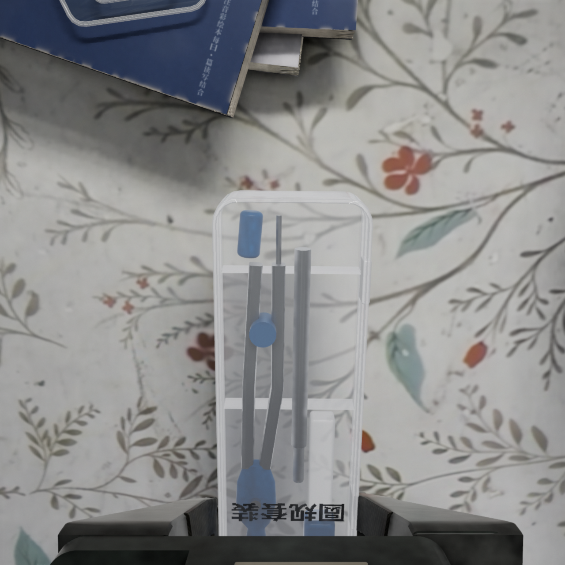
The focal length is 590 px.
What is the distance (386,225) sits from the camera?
0.20m

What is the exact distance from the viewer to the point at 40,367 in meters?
0.21

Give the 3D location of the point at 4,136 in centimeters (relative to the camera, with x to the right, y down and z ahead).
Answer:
(-9.1, -4.8, 19.2)

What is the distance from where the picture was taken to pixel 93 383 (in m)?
0.21

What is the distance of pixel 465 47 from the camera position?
184mm

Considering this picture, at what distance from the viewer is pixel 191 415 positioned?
21.1cm

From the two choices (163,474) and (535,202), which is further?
(163,474)

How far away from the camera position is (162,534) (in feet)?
0.35

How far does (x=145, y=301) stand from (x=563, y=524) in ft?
0.57

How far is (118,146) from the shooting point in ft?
0.63

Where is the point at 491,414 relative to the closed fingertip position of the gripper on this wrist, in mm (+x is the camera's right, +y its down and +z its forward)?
(73, -28, 26)

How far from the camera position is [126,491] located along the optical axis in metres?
0.22

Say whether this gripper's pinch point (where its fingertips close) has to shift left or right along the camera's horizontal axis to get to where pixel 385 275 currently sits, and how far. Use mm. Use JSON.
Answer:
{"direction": "right", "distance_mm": 33}

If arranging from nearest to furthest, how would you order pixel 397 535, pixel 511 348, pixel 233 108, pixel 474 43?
pixel 397 535 → pixel 233 108 → pixel 474 43 → pixel 511 348

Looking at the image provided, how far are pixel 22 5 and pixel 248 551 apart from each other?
13.9 centimetres

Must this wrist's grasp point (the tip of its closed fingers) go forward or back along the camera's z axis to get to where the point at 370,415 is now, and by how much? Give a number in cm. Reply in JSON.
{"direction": "forward", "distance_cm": 2.7}

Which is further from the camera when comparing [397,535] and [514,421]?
[514,421]

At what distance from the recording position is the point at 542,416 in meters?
0.21

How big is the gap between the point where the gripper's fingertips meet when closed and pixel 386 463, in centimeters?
4.9

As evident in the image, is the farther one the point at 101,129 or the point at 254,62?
the point at 101,129

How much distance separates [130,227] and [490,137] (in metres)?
0.12

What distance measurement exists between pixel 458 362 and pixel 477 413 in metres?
0.02

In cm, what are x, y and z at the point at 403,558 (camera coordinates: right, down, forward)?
(2.0, 4.7, 9.9)

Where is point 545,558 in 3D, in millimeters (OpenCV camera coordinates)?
(99, 104, 221)

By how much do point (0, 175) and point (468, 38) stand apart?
0.516 ft

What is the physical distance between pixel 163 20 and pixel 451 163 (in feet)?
0.33

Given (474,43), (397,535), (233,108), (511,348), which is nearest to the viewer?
(397,535)
